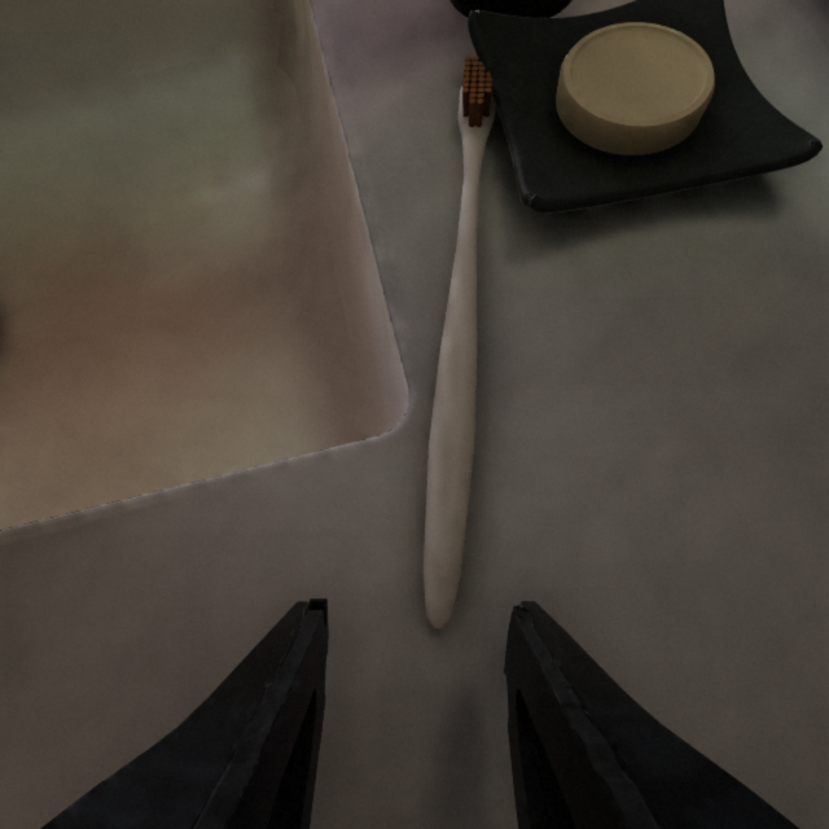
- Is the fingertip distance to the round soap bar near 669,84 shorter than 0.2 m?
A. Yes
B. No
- A. Yes
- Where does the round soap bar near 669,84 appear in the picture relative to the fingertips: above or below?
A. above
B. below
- A. above
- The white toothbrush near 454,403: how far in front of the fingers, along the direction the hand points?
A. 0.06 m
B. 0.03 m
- A. 0.06 m
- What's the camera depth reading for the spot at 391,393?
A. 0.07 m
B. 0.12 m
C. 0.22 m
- C. 0.22 m
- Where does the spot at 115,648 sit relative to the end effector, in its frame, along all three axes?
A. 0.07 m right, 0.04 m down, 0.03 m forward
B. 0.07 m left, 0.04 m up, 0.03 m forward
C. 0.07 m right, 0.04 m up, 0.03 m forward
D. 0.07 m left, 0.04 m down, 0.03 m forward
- D. 0.07 m left, 0.04 m down, 0.03 m forward
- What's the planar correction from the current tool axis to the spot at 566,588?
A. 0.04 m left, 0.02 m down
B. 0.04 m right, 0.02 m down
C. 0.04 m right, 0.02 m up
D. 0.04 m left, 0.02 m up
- B. 0.04 m right, 0.02 m down
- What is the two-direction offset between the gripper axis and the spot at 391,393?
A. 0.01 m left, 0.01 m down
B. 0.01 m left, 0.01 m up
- A. 0.01 m left, 0.01 m down
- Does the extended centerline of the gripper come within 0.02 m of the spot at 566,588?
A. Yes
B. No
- B. No
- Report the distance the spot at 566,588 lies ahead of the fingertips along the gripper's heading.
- 0.03 m
